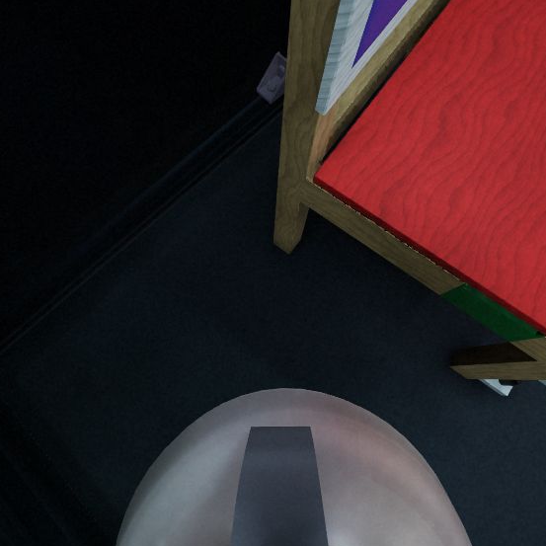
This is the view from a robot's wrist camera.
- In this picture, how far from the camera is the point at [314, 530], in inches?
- Roughly 3.1 in from the viewpoint.
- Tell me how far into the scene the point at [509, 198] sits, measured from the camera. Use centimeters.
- I'd estimate 21.0 cm.
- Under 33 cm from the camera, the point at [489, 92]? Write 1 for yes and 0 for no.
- 1
